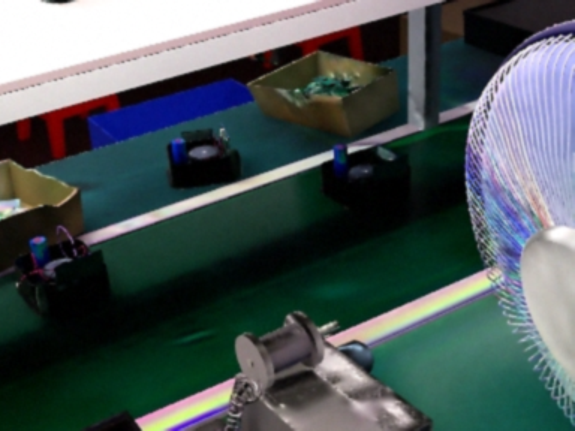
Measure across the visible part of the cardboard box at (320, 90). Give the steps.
Real size ≈ 27.4 cm
Edge pixels: (262, 76), (399, 109)
Size in pixels = sqrt((399 - 262)^2 + (109 - 76)^2) = 141 px
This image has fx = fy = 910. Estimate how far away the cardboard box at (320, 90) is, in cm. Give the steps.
Distance from the camera = focal length * real size / size in pixels = 910 * 27.4 / 141 = 176.8 cm
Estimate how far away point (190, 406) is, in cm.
104.6
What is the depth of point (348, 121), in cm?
166.1
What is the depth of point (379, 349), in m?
1.114
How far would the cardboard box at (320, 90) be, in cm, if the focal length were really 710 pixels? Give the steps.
Distance from the camera = focal length * real size / size in pixels = 710 * 27.4 / 141 = 138.0 cm
